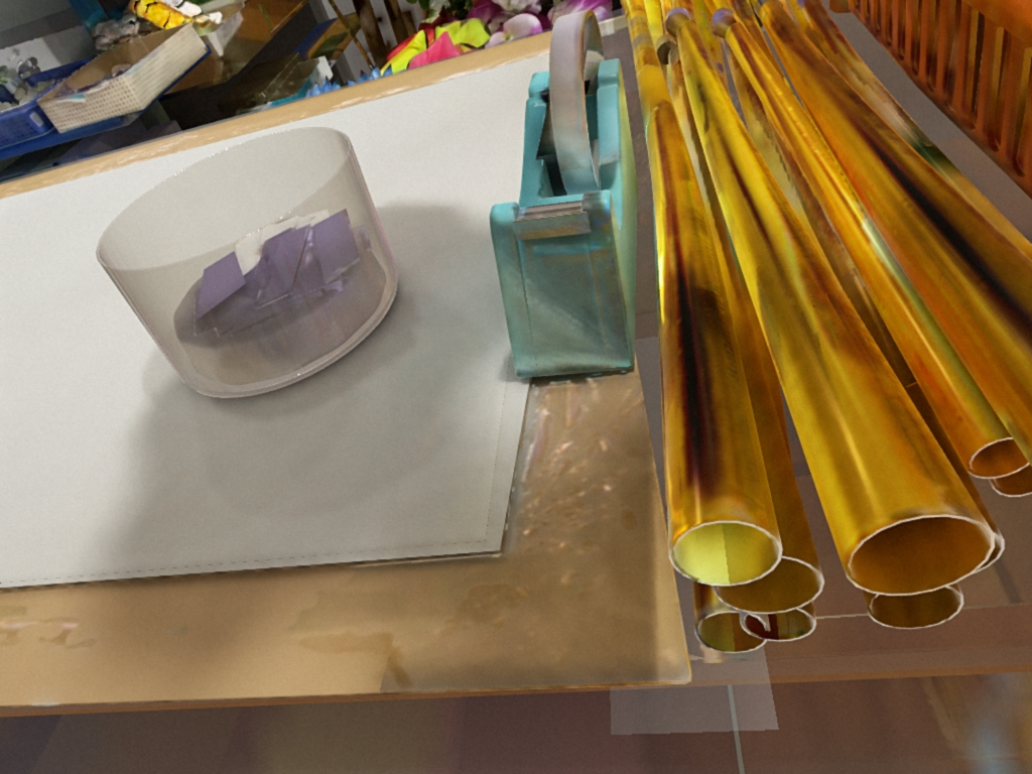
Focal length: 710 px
For the clear plastic tub, is its width over 300 mm? Format: JSON
=> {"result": false}
Estimate the real-world distance between the gold roll @ <972, 253> and the tan rectangular sheet @ <590, 559>. (in mm) Format: JSON
=> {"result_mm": 134}
